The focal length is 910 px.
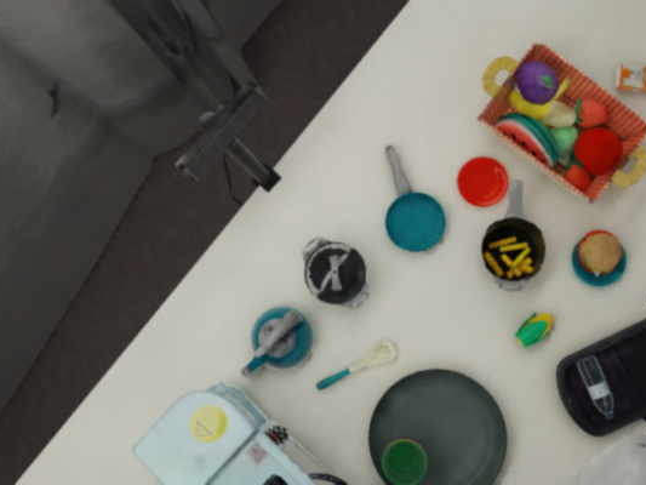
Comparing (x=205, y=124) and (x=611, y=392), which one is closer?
(x=205, y=124)

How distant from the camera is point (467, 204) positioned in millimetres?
1732

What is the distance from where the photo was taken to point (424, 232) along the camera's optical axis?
173.2 cm

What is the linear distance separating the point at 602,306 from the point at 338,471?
0.581 meters

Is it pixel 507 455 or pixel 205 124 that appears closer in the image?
pixel 205 124

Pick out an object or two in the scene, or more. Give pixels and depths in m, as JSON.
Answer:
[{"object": "cream toy food", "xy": [560, 113], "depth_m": 1.653}, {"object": "red saucer", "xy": [482, 186], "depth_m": 1.730}, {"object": "red toy apple", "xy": [592, 150], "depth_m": 1.621}, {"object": "purple toy fruit", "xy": [529, 76], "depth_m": 1.626}]

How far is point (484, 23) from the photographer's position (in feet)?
5.796

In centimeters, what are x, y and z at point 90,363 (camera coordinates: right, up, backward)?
(-65.4, -33.9, -257.2)

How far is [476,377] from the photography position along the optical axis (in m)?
1.694

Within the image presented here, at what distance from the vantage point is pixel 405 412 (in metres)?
1.695

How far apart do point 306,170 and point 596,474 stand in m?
0.832

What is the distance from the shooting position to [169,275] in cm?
257.6

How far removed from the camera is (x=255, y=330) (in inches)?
66.46

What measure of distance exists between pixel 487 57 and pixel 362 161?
0.315 meters

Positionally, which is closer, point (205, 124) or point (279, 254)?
point (205, 124)

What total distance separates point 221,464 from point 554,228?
74.9 centimetres

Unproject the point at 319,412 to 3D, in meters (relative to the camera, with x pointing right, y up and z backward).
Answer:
(-0.007, -0.321, -1.718)

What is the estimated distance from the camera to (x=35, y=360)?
2.589m
